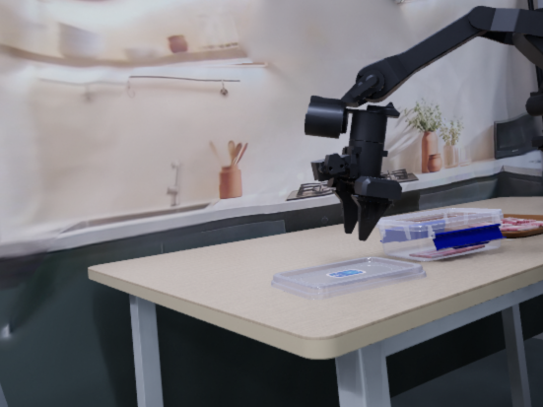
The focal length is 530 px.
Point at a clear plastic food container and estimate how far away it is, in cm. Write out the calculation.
Pixel: (417, 237)
Edge pixels: (382, 242), (503, 225)
Size in the image = sqrt((503 - 382)**2 + (242 - 225)**2) = 122 px
Physical size ~ 21.5 cm
Depth = focal length * physical size / size in the image = 530 * 21.5 / 122 = 93.4 cm
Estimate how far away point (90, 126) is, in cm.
130.4
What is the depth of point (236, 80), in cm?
150.6
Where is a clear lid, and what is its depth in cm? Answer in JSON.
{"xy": [325, 286], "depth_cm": 72.8}
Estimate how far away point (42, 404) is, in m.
1.17
